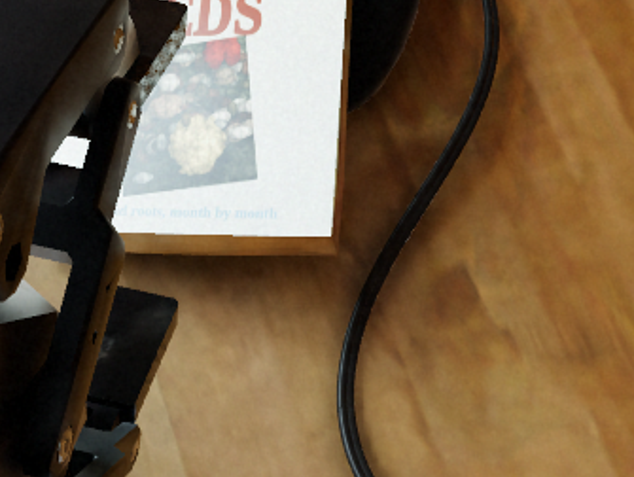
> Which has the larger distance to the camera, the black power cable seen at (x=347, y=360) or the spot at (x=67, y=362)?
the black power cable seen at (x=347, y=360)
> What is the distance between the camera and the spot at (x=229, y=25), in centimeters?
34.9 cm
> How far away does the spot at (x=93, y=428) sit from the point where this was shot, in centimeters?
22.7 cm
